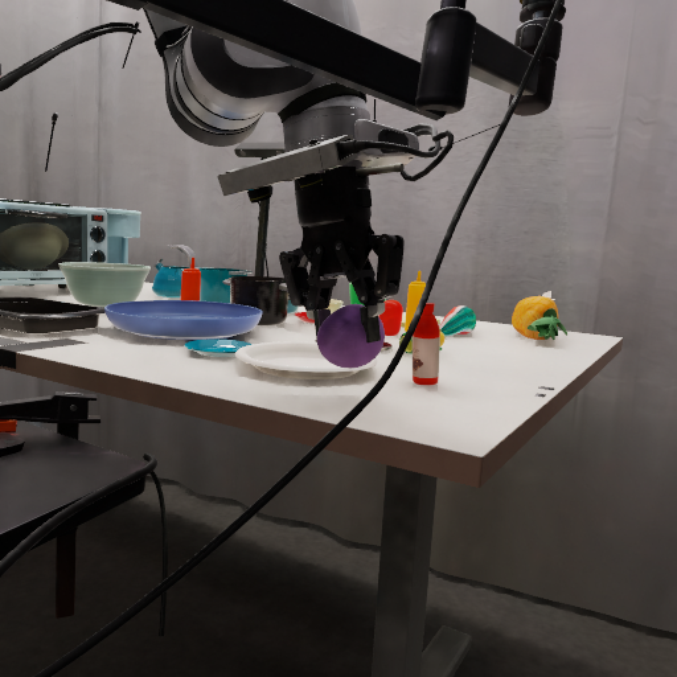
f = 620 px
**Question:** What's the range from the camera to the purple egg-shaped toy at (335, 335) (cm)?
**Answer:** Looks like 60 centimetres.

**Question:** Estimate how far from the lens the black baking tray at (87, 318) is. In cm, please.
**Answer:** The depth is 97 centimetres.

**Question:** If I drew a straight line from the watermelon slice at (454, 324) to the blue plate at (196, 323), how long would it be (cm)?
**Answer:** Approximately 47 centimetres.

